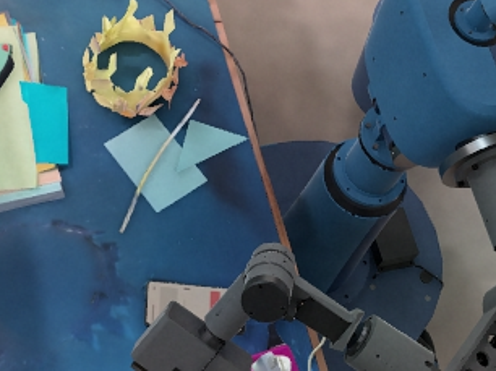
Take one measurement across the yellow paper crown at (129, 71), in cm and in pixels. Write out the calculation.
Real size ≈ 17.4 cm
Edges: (114, 111), (152, 17)
Size in pixels = √((152 - 114)² + (111 - 17)²) = 101 px
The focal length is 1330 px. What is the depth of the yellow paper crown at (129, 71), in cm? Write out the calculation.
Depth = focal length × real size / size in pixels = 1330 × 17.4 / 101 = 229.1 cm
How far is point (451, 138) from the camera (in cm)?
195.6
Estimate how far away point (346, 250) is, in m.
2.501
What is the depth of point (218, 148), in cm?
225.9
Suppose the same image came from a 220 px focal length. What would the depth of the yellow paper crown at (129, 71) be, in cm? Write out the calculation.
Depth = focal length × real size / size in pixels = 220 × 17.4 / 101 = 37.9 cm
